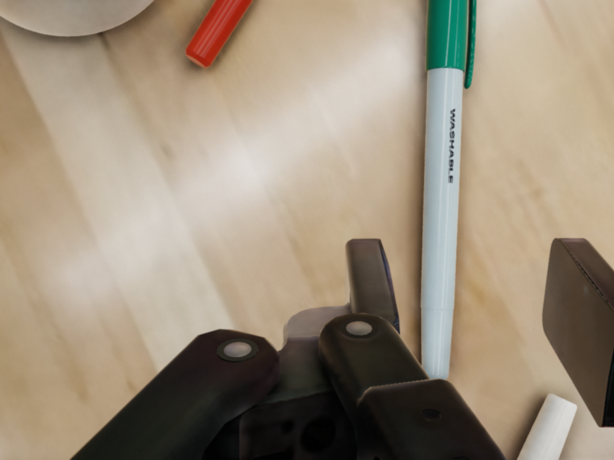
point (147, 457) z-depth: 9.2 cm
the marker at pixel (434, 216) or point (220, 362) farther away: The marker at pixel (434, 216)
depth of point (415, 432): 8.9 cm
